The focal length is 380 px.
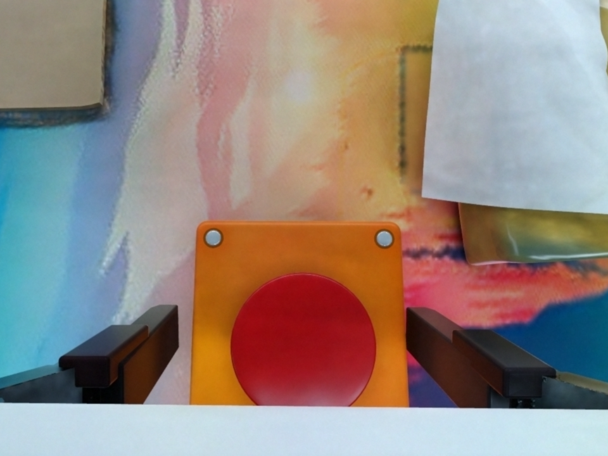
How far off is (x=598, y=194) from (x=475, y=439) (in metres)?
0.14

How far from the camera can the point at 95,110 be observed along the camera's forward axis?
0.639 feet

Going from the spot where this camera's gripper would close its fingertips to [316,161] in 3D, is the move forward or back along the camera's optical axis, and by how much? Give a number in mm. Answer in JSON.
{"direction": "forward", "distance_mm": 60}

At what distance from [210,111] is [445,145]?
0.390 feet

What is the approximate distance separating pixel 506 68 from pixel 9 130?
0.24 meters

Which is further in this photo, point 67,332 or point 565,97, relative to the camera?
point 67,332

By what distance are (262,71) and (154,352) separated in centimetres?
15.9

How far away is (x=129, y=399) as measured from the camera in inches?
3.30

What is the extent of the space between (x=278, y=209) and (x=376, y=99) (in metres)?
0.08

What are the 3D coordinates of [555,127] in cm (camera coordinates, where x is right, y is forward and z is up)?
(9.4, 14.8, 3.8)

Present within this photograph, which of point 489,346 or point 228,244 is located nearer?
point 489,346

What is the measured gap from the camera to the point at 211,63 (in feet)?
0.67

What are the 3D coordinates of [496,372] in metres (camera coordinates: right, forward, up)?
(0.041, 0.083, -0.031)

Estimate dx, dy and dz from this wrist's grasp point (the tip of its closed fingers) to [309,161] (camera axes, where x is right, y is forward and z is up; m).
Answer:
(0.006, 0.060, 0.071)

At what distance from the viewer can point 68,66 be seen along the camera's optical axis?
19.0 cm

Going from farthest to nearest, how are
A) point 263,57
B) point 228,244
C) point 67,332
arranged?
1. point 263,57
2. point 67,332
3. point 228,244

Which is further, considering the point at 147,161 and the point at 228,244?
the point at 147,161

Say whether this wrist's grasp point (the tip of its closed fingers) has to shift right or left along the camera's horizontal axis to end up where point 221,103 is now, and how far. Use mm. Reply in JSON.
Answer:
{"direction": "left", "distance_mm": 41}

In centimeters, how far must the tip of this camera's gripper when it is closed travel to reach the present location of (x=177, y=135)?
12.1

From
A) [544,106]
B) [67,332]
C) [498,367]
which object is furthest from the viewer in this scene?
[67,332]

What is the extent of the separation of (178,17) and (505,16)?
0.16m

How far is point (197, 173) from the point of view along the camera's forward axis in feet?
0.64

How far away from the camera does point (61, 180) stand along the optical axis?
7.40 inches

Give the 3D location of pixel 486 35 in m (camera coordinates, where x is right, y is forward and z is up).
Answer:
(0.072, 0.156, 0.077)

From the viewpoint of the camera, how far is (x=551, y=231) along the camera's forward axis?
15.6 centimetres

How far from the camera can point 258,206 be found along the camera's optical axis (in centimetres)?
19.3

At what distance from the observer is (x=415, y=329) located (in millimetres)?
132
